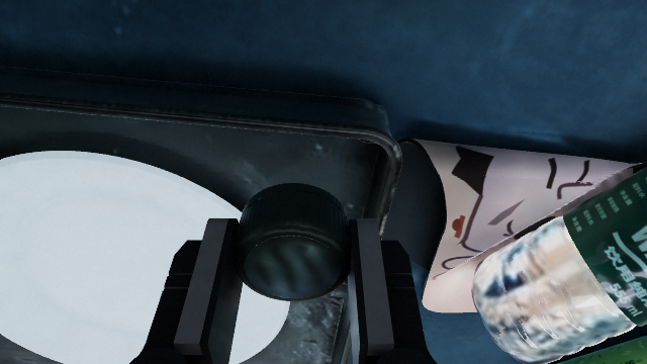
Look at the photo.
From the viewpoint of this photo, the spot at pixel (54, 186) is 10.4 inches away.
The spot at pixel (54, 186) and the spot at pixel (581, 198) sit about 11.0 inches from each other.
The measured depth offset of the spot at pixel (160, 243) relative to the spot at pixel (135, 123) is 2.0 inches.
